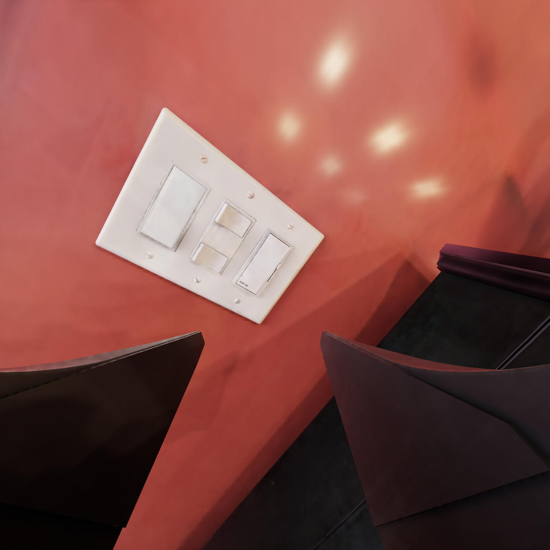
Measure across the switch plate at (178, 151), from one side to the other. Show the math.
Physical size ≈ 12.1 cm
Edges: (185, 287), (244, 170)
Size in pixels = sqrt((244 - 185)^2 + (287 - 170)^2) = 131 px
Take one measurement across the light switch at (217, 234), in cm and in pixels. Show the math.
Physical size ≈ 3.3 cm
Edges: (206, 228), (238, 247)
Size in pixels = sqrt((238 - 206)^2 + (247 - 228)^2) = 37 px
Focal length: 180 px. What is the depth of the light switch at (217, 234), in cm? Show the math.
Depth = focal length * physical size / size in pixels = 180 * 3.3 / 37 = 16.1 cm
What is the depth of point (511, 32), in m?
0.17
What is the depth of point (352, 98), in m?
0.16
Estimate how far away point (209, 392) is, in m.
0.24
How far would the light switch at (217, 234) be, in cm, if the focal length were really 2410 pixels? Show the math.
Depth = focal length * physical size / size in pixels = 2410 * 3.3 / 37 = 214.9 cm
